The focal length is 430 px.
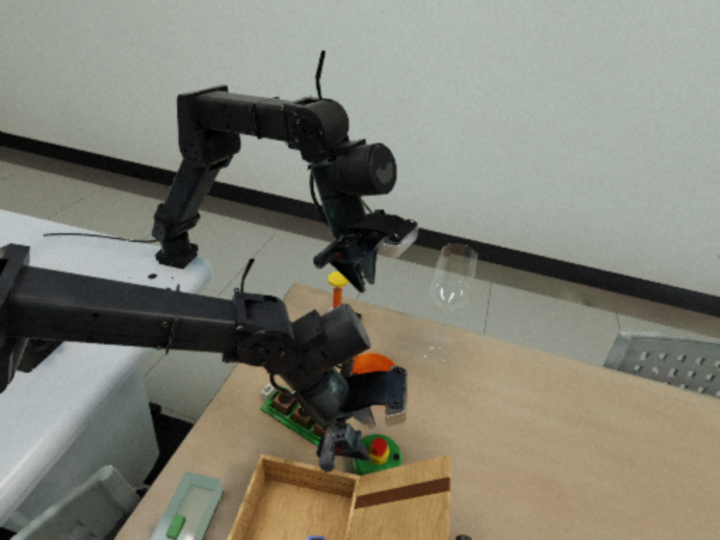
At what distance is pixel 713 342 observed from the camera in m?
0.812

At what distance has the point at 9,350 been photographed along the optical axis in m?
0.367

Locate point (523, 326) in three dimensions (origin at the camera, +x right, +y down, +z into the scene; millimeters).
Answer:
(748, 260, 1977)

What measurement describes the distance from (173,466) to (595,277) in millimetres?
2179

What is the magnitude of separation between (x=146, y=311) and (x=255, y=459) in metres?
0.344

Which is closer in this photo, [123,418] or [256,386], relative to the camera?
[256,386]

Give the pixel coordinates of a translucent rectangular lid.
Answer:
(206, 491)

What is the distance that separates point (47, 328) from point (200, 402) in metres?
1.286

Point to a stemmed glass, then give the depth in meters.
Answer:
[446,287], 0.709 meters

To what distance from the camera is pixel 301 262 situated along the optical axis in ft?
7.356

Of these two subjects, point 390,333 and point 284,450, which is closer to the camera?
point 284,450

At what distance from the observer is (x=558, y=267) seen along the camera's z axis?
2.245 metres

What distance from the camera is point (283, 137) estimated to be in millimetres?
599

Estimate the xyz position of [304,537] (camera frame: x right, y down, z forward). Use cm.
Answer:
(-7.1, 34.4, 55.6)

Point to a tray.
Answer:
[266, 394]

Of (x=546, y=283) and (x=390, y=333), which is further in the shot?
(x=546, y=283)

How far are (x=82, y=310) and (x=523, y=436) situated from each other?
2.119ft

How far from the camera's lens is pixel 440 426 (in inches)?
27.74

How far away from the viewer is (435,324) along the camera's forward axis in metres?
0.891

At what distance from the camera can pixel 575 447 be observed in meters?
0.692
